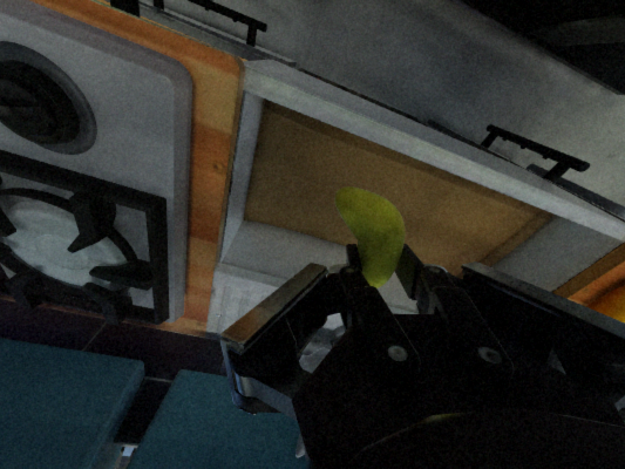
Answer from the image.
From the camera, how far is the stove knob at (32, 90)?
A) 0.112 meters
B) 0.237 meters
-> A)
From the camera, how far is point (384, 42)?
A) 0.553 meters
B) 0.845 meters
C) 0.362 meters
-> A)
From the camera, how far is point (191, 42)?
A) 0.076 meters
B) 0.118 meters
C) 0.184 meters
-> B)
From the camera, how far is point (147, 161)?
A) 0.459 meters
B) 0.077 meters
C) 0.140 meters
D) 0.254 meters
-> C)
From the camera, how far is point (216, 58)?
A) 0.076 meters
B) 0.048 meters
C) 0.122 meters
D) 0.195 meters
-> C)
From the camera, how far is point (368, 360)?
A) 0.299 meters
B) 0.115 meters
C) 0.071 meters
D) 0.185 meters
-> C)
